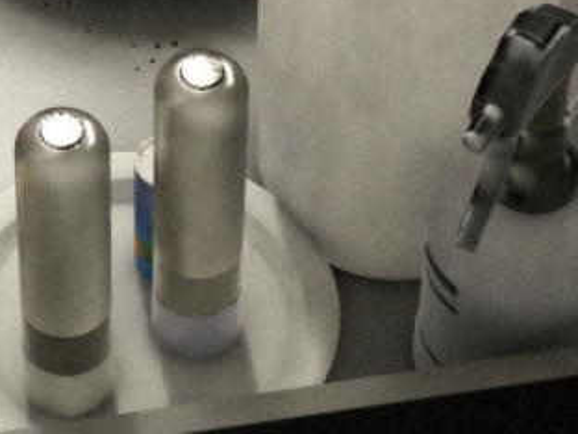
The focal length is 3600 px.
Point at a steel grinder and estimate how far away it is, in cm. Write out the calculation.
Position in the image: (213, 149)
Endpoints: (153, 202), (244, 203)
Span in the image = sqrt((244 - 153)**2 + (203 - 202)**2) = 91 px
True span ~ 4.9 cm
Depth = focal length * true span / span in the image = 3600 * 4.9 / 91 = 193.8 cm
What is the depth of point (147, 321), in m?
2.048
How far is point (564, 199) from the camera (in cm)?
188.1
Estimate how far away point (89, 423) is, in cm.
189.2
